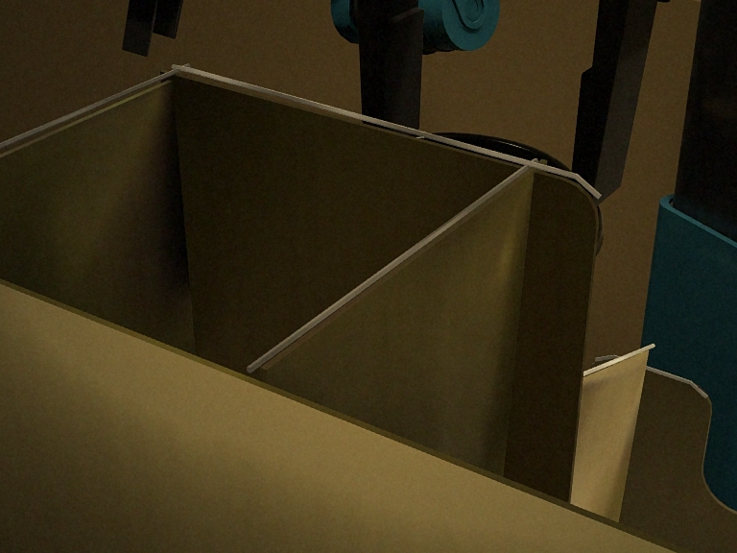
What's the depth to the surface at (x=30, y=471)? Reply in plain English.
Approximately 267 mm.
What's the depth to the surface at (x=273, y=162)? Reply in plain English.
Approximately 330 mm.
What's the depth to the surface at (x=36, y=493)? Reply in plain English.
Approximately 269 mm.
